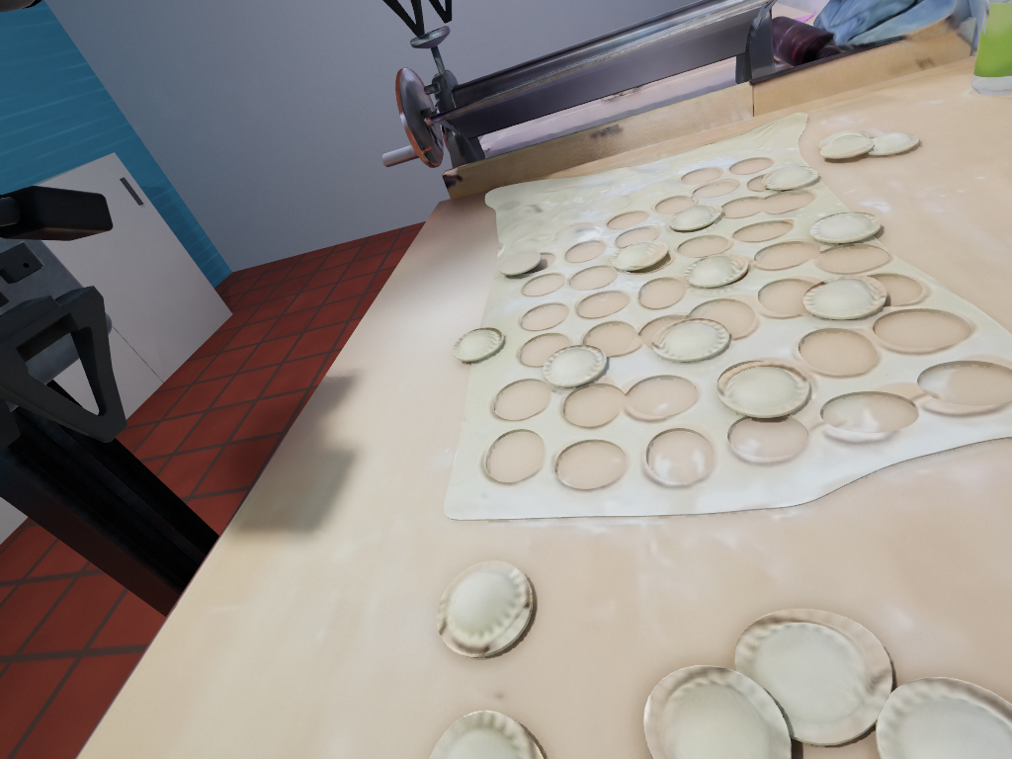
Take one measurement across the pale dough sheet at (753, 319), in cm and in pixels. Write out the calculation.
Real size ~ 32.9 cm
Endpoints: (466, 392), (929, 275)
Apparent size = sqrt((929 - 466)**2 + (392 - 275)**2) = 478 px
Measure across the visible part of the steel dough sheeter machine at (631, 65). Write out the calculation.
Real size ~ 50.3 cm
Endpoints: (428, 125), (771, 25)
Apparent size = sqrt((771 - 428)**2 + (125 - 25)**2) = 357 px
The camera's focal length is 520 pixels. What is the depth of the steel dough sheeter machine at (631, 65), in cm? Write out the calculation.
Depth = focal length * real size / apparent size = 520 * 50.3 / 357 = 73.3 cm
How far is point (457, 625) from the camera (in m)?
0.252
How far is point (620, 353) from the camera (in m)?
0.384
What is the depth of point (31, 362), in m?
0.525
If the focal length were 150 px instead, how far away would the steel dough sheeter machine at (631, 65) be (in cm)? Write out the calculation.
Depth = focal length * real size / apparent size = 150 * 50.3 / 357 = 21.1 cm
